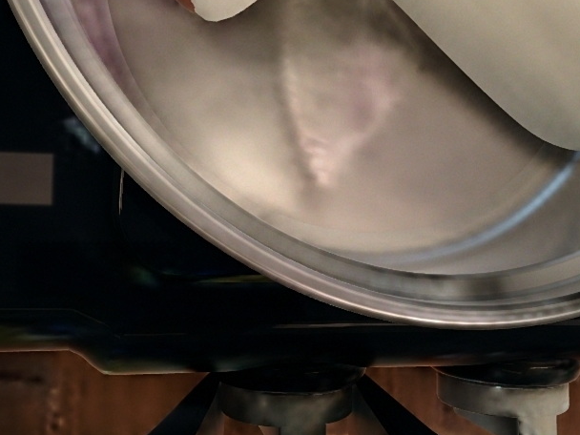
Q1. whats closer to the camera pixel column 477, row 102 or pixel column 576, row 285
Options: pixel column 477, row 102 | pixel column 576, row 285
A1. pixel column 576, row 285

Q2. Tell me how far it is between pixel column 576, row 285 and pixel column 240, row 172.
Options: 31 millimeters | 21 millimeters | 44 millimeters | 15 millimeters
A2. 44 millimeters

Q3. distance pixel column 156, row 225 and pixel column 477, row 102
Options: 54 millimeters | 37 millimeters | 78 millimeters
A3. 54 millimeters

